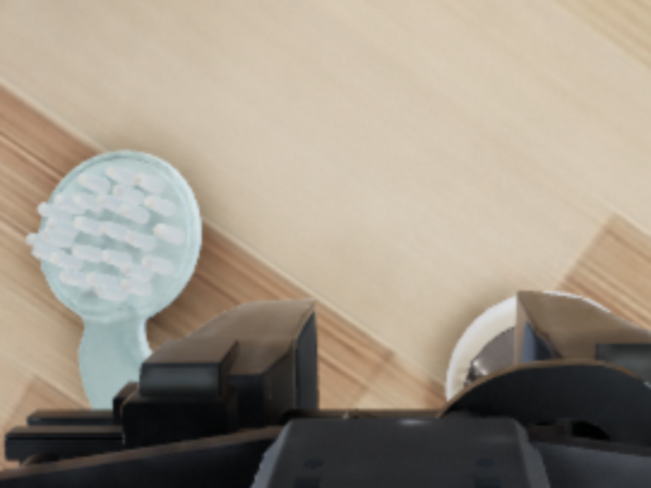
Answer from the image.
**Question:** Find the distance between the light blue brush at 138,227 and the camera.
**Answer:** About 23.9 cm from the camera.

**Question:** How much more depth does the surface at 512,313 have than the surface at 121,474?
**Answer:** 11.6 cm more distance.

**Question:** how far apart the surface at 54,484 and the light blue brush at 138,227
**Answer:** It's about 13.8 cm.

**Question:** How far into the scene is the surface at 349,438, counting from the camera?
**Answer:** 9.7 cm or so.

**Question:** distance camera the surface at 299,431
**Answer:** About 10.0 cm from the camera.

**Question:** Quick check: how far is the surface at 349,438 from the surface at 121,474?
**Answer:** roughly 2.5 cm

